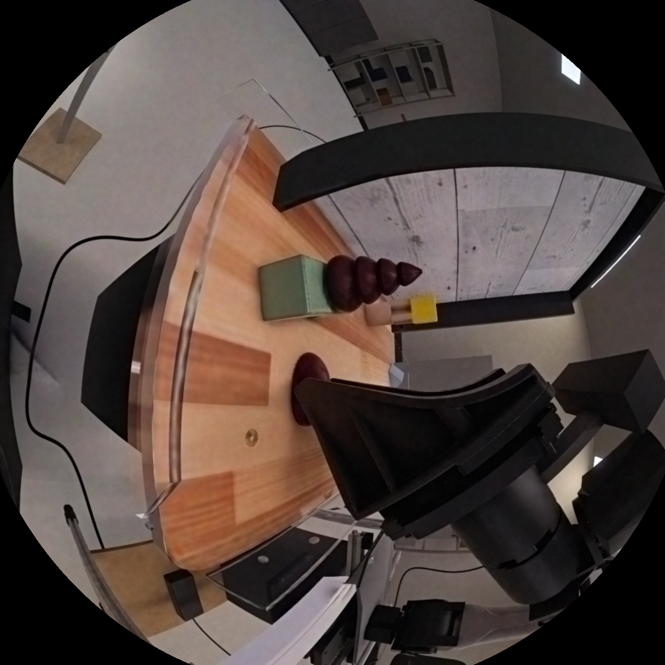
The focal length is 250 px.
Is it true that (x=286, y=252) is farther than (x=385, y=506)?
Yes

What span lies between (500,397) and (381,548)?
25.7 cm

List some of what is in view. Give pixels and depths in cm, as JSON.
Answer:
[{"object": "yellow block", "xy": [423, 305], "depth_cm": 26.7}, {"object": "dark red ridged cone", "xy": [359, 285], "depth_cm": 12.5}, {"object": "wooden cylinder", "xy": [377, 312], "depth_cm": 28.8}]

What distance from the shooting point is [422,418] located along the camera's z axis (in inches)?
4.08

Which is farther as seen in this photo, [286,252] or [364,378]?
[364,378]

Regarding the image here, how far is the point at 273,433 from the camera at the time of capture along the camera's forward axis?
12.5 cm

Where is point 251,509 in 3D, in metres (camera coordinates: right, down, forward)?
(-0.041, 0.089, 0.098)

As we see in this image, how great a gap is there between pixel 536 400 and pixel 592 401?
0.056 metres

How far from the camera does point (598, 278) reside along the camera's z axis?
20.8 cm

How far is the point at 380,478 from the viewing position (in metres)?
0.105

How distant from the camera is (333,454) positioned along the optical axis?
115 mm

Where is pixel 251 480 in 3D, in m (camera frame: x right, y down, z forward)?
(-0.040, 0.073, 0.103)

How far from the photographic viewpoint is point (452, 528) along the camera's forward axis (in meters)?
0.089

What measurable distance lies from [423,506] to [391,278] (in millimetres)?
125

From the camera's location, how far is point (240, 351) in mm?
111

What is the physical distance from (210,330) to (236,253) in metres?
0.042

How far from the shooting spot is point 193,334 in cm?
8.7
